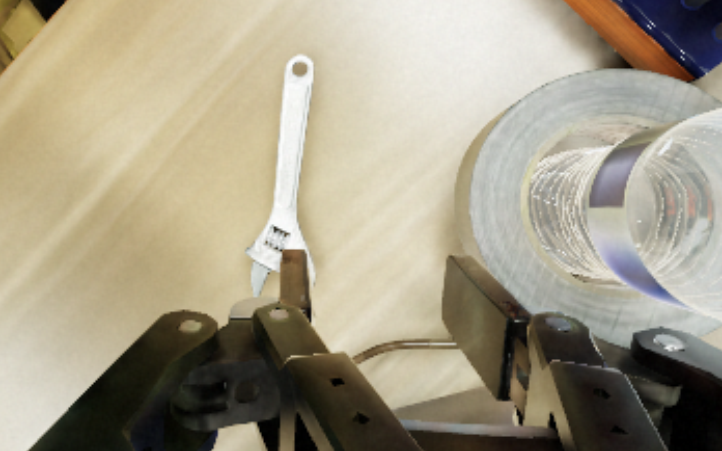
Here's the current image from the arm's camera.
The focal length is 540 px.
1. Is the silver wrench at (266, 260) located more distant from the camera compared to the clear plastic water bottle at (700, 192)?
Yes.
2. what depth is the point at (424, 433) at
About 3.7 in.
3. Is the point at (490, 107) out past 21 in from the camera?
No.
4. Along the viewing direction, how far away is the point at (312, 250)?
About 13.0 in.
